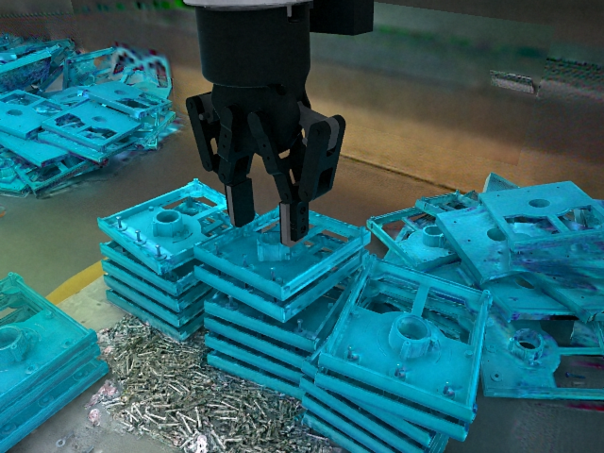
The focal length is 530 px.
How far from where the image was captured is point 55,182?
2.348 ft

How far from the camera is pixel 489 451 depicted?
0.414m

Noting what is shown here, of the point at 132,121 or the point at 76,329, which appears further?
the point at 132,121

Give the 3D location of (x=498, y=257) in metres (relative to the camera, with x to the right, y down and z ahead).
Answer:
(0.189, 0.029, 0.508)

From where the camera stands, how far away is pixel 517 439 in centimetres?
42.4

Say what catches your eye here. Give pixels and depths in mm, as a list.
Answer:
- flat beige sheet [82, 428]: 396 mm

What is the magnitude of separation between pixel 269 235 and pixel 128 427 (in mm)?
181

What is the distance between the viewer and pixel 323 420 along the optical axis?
39.9cm

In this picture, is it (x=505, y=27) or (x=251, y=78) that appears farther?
(x=505, y=27)

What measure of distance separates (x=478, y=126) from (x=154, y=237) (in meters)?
0.452

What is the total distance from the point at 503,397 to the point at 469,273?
0.124 meters

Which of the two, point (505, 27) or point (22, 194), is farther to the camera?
point (22, 194)

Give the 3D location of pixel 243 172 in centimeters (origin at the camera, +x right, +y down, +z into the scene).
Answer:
(-4.6, -4.3, 42.4)

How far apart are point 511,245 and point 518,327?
0.084 meters

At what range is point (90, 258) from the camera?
0.606 m

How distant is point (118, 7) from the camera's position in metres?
0.933

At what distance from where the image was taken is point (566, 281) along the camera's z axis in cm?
49.5

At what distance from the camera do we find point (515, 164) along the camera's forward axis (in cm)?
69.8
